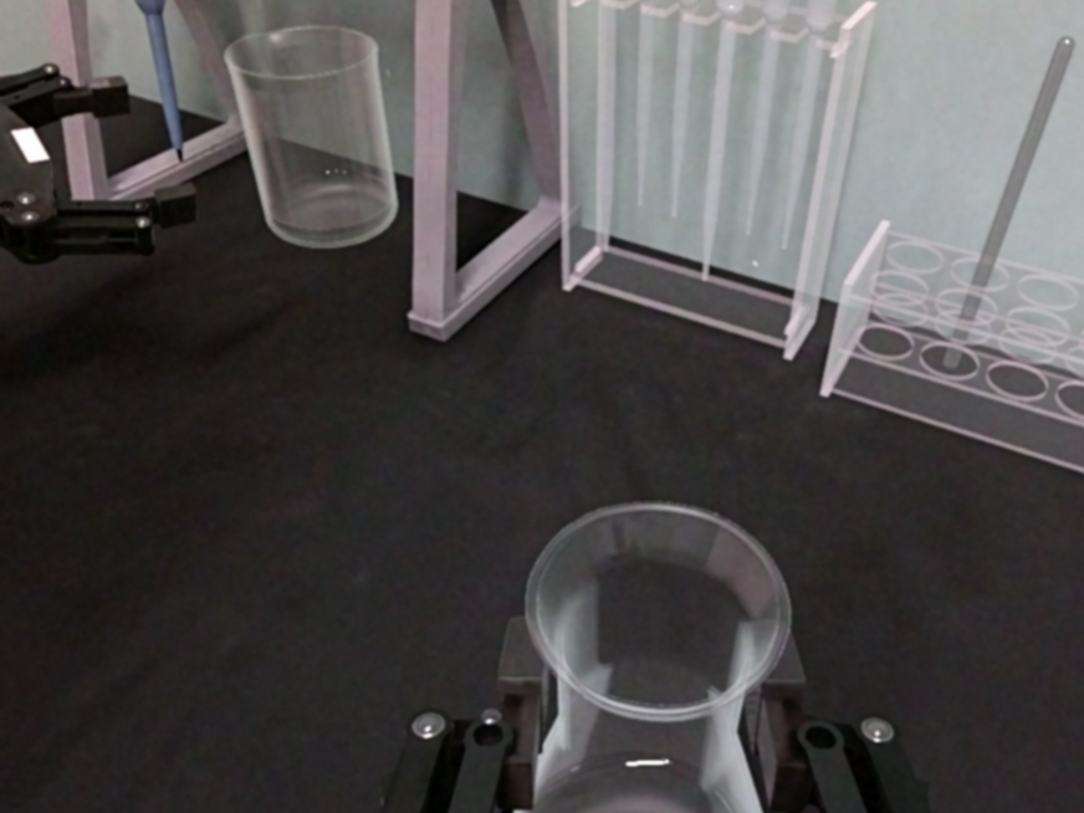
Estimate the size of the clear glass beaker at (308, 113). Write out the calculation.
Physical size ≈ 14.5 cm
Edges: (297, 26), (326, 247)
Size in the image = √((326 − 297)² + (247 − 26)²) = 223 px
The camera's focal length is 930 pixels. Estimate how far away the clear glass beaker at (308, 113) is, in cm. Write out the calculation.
Distance = focal length × physical size ÷ size in the image = 930 × 14.5 ÷ 223 = 60.5 cm
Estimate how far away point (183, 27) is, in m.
0.74
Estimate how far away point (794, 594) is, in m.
0.42
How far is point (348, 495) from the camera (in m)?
0.45
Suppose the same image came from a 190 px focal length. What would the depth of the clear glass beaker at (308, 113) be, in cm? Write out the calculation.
Distance = focal length × physical size ÷ size in the image = 190 × 14.5 ÷ 223 = 12.4 cm
